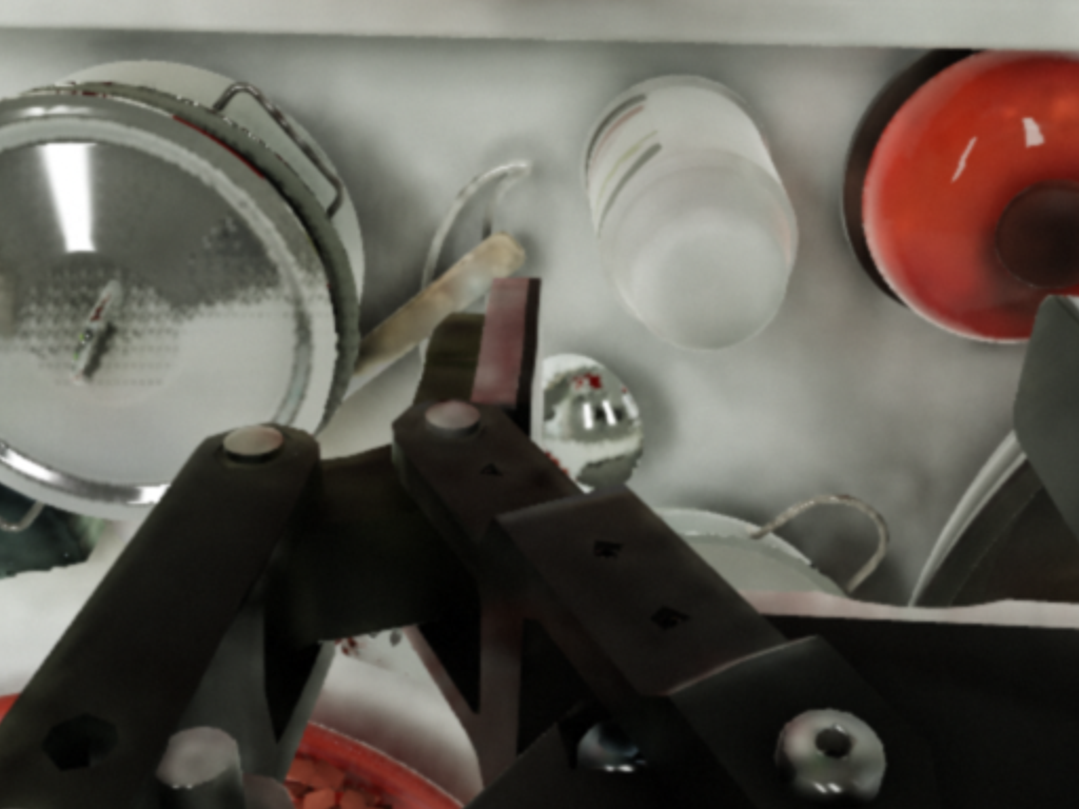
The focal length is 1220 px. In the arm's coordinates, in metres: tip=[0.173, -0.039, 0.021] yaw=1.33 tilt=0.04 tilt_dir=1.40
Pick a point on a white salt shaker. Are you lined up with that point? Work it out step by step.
White salt shaker: pixel (730, 220)
Going straight down, the gripper lands at: (720, 197)
Gap right in the picture ≈ 0.001 m
Gap up in the picture ≈ -0.003 m
Picture right, in the arm's axes = (cos(yaw), sin(yaw)) = (cos(1.33), sin(1.33)) = (0.238, 0.971)
Picture up, in the arm's axes = (-sin(yaw), cos(yaw)) = (-0.971, 0.238)
Move = gap right * picture right + gap up * picture up = 0.001 * (0.238, 0.971) + (-0.003) * (-0.971, 0.238) = (0.003, 0.000) m
Goal = tip + move = (0.173, -0.039) + (0.003, 0.000) = (0.176, -0.039) m
Distance to move = sqrt(0.003^2 + 0.000^2) = 0.003 m
Lined up (within 0.02 m)? 0.003 < 0.02, so yes
